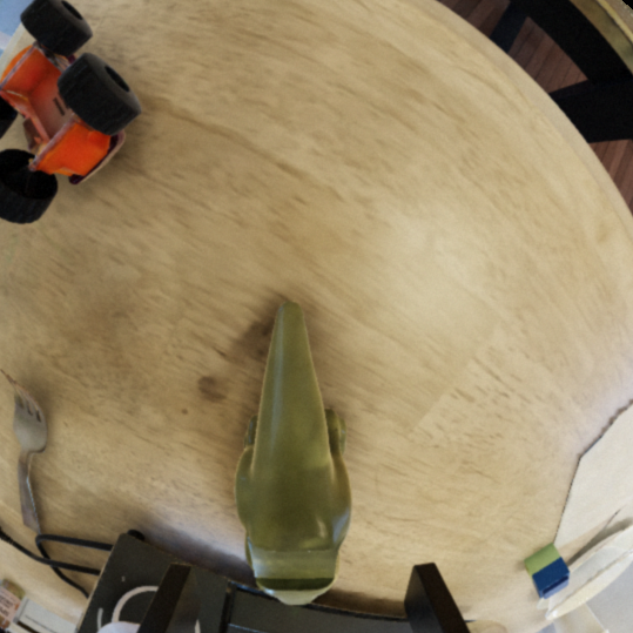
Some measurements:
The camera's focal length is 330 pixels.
[request] How should the TCP move, along its own three axes, to reach the silver fork?
A. right: 6.5 inches; down: 0.8 inches; forward: 2.2 inches
B. left: 6.5 inches; down: 0.8 inches; forward: 2.2 inches
C. right: 6.5 inches; up: 0.8 inches; forward: 2.2 inches
D. left: 6.5 inches; up: 0.8 inches; forward: 2.2 inches
[reply] D
[request] sideways move needed to align with the point at (546, 109)?
A. right: 4.3 inches
B. left: 4.3 inches
[reply] A
[request] can u tell if the off-white napkin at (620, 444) is left or right of gripper
A. left
B. right
[reply] B
[request] What's the approach-axis offset to the point at (311, 112) from the fingertips?
[reply] 0.9 inches
[request] Checking: how far is the off-white napkin from my camera right now?
A. 6.1 inches
B. 3.0 inches
C. 24.4 inches
D. 12.2 inches
[reply] A
[request] Move the jaws to point at the point at (311, 112): how far each way?
A. right: 0.1 inches; down: 6.2 inches
B. right: 0.1 inches; up: 6.2 inches
[reply] B
[request] Does the ray from the fingers go within 2 inches of the point at (309, 263)?
A. No
B. Yes
[reply] A
[request] Along the gripper's forward direction, how far do the fingertips have left to the point at (546, 109)?
A. 1.4 inches
B. 0.7 inches
[reply] B
